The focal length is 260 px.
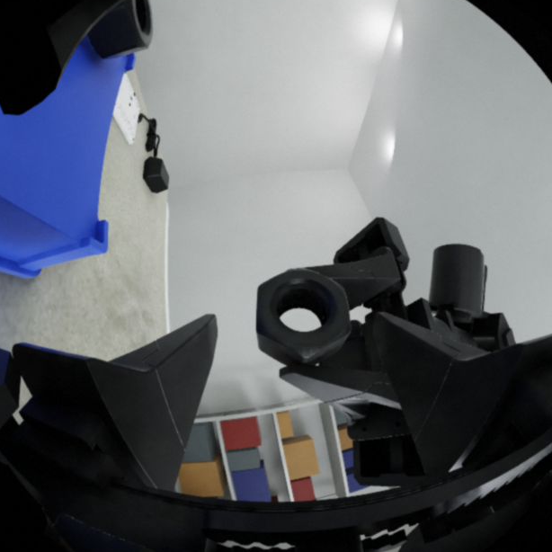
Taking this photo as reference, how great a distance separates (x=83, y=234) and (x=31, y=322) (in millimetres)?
73

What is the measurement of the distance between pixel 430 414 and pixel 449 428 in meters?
0.01

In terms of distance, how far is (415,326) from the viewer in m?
0.09

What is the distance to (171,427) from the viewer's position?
0.207 ft

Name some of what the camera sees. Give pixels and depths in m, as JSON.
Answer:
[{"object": "black power adapter", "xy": [152, 177], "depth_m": 0.359}]

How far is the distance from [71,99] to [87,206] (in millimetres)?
61

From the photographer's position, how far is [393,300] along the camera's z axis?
0.559 ft

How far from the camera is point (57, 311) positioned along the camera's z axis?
13.9 cm

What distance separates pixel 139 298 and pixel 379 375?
11.75 inches

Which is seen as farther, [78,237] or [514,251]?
[514,251]

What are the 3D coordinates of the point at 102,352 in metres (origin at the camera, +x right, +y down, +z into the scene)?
(-0.155, 0.069, 0.193)

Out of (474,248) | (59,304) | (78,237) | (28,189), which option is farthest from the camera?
(474,248)

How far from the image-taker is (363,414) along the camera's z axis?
0.432ft

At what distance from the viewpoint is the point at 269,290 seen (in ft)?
0.39

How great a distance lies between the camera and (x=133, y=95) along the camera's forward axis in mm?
282

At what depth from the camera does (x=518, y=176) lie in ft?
3.31

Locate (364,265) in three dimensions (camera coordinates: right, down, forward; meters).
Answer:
(0.053, -0.006, 0.150)

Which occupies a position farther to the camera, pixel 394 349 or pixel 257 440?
pixel 257 440
